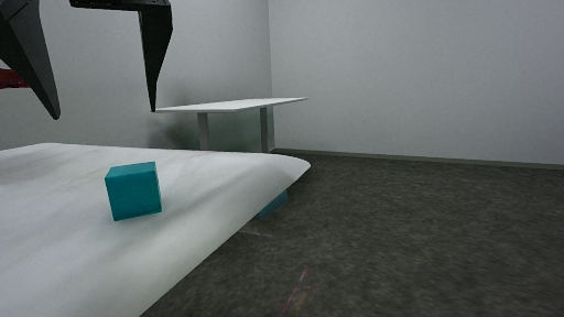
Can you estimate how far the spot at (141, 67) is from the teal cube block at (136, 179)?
174 centimetres.

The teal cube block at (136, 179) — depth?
24 centimetres.

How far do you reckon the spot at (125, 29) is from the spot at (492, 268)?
231 centimetres.

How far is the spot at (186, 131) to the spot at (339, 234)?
138 centimetres.

